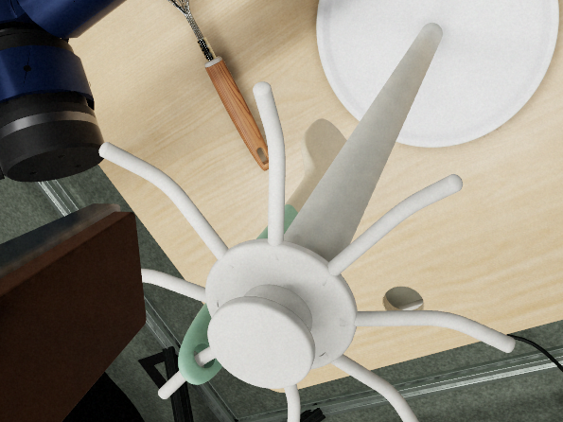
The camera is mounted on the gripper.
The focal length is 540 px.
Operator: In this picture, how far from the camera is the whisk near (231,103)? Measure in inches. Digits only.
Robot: 22
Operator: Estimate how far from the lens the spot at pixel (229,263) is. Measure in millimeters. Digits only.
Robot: 136
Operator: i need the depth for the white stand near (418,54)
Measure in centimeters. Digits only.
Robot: 36
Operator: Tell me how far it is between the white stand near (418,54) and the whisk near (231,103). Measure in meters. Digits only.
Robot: 0.24
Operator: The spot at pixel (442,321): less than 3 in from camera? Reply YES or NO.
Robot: NO
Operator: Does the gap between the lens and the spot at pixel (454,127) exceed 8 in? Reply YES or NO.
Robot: YES
